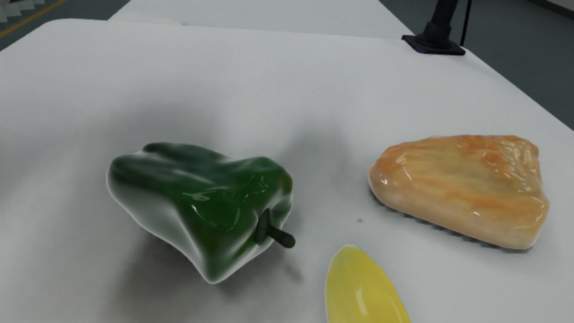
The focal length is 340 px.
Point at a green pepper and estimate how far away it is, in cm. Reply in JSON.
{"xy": [187, 205], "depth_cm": 13.2}
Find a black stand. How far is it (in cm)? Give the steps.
Position in the image: (442, 44)
Opposite edges: (433, 54), (434, 24)
Span in the image = sqrt((434 - 433)^2 + (54 - 24)^2) = 30 px
True span: about 4.2 cm
Depth = focal length * true span / span in the image = 340 * 4.2 / 30 = 47.6 cm
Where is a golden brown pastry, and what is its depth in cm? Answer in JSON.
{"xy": [452, 173], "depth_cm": 22.0}
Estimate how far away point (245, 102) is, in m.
0.329
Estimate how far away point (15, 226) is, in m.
0.195
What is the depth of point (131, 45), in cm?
41.6
